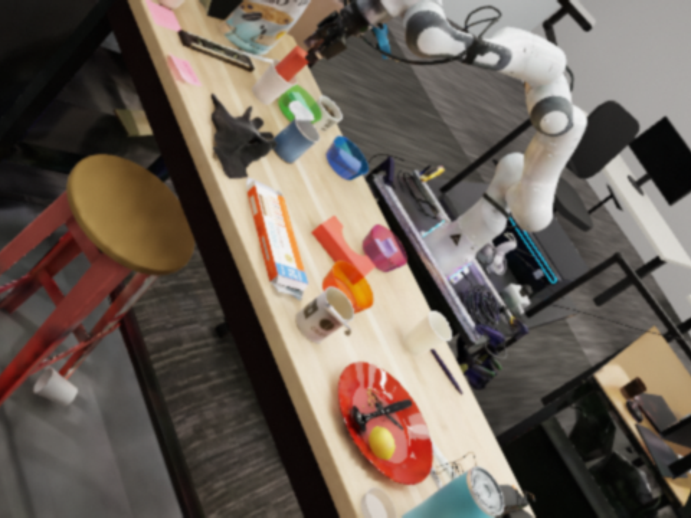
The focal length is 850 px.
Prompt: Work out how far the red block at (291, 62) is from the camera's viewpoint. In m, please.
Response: 2.0 meters

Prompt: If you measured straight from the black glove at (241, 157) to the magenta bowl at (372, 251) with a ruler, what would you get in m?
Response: 0.4 meters

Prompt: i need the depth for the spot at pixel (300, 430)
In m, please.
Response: 1.5 meters

